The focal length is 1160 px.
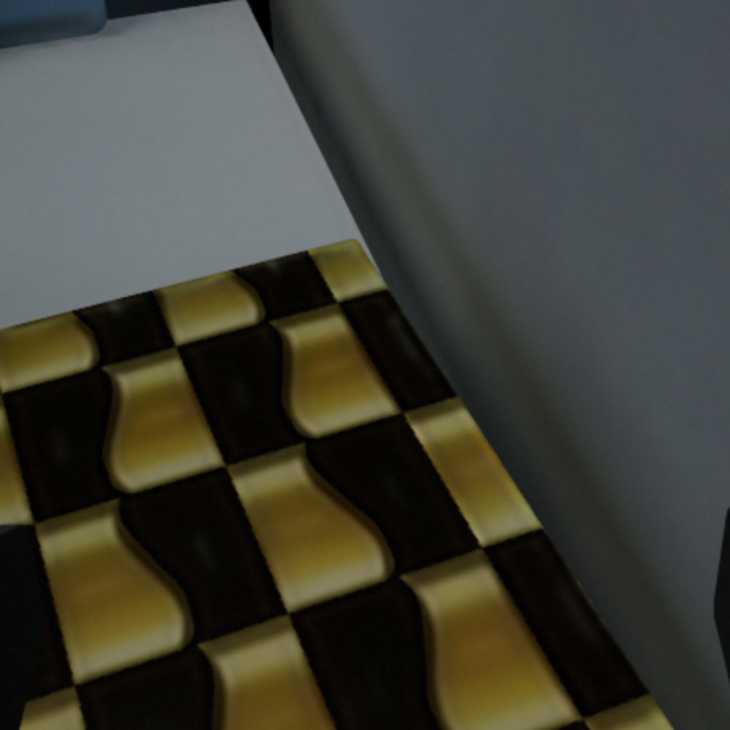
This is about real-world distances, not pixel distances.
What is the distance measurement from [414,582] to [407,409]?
56 mm

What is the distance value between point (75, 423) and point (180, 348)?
3.8cm

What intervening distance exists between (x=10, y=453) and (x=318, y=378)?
3.28 inches

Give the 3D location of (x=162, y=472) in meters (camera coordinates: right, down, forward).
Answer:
(-0.052, 0.027, 0.295)

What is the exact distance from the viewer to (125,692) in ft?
0.815

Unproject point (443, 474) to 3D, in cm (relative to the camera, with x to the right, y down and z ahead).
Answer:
(2.0, 2.8, 29.2)

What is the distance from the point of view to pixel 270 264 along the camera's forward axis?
356mm

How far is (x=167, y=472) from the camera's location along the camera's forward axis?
295 mm

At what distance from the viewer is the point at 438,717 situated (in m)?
0.242

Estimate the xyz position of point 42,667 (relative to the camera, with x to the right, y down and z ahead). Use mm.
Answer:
(-71, 67, 253)

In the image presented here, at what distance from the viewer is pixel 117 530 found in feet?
0.922

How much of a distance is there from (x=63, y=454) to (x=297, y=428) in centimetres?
6.1

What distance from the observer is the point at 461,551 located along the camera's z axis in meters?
0.274

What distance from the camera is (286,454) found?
298mm

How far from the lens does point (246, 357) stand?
0.325m

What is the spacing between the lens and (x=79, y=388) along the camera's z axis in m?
0.318

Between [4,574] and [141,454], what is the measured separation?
183 mm

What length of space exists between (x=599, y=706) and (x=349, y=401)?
10.7 cm
